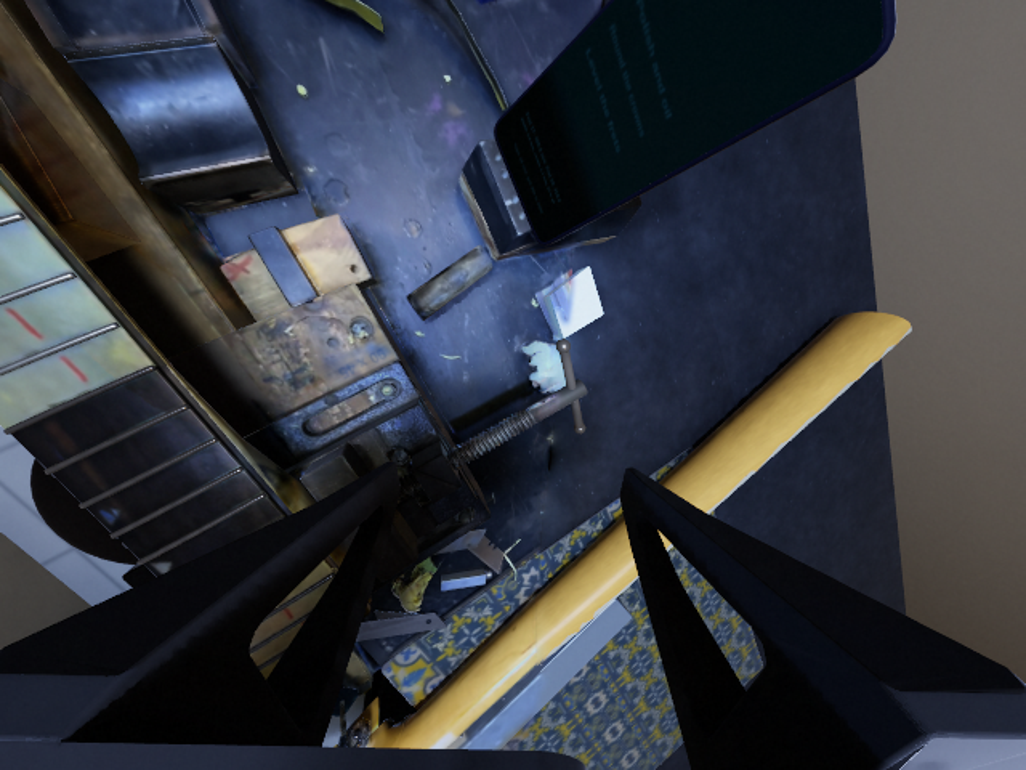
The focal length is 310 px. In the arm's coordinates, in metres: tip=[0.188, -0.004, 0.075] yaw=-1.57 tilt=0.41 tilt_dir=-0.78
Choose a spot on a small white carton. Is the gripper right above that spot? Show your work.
Small white carton: pixel (566, 307)
Going straight down, the gripper lands at: (455, 392)
Offset right in the image: about 0.090 m
Offset up in the image: about 0.074 m
Image right, in the arm's axes = (cos(yaw), sin(yaw)) = (cos(-1.57), sin(-1.57)) = (0.001, -1.000)
Image up, in the arm's axes = (-sin(yaw), cos(yaw)) = (1.000, 0.001)
Move = offset right * image right + offset up * image up = 0.090 * (0.001, -1.000) + 0.074 * (1.000, 0.001) = (0.074, -0.090) m
Target = tip + move = (0.188, -0.004) + (0.074, -0.090) = (0.262, -0.094) m
Length of the move = sqrt(0.074^2 + (-0.090)^2) = 0.117 m
Lined up (within 0.02 m)? 0.117 >= 0.02, so no
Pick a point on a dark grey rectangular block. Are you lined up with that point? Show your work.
Dark grey rectangular block: pixel (441, 283)
Going straight down, the gripper lands at: (455, 392)
Offset right in the image: about -0.014 m
Offset up in the image: about 0.083 m
Image right, in the arm's axes = (cos(yaw), sin(yaw)) = (cos(-1.57), sin(-1.57)) = (0.001, -1.000)
Image up, in the arm's axes = (-sin(yaw), cos(yaw)) = (1.000, 0.001)
Move = offset right * image right + offset up * image up = -0.014 * (0.001, -1.000) + 0.083 * (1.000, 0.001) = (0.083, 0.014) m
Target = tip + move = (0.188, -0.004) + (0.083, 0.014) = (0.271, 0.010) m
Length of the move = sqrt(0.083^2 + 0.014^2) = 0.084 m
Lined up (within 0.02 m)? 0.084 >= 0.02, so no
